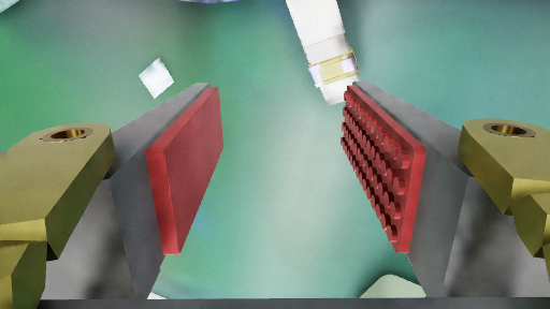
the point at column 322, row 205 distance from the small pale scrap at column 156, row 75 ... 12.6cm.
dist the point at column 518, row 41 to the point at column 191, row 237 ... 23.0cm.
the small pale scrap at column 156, row 75 distance from viewpoint ... 17.9cm.
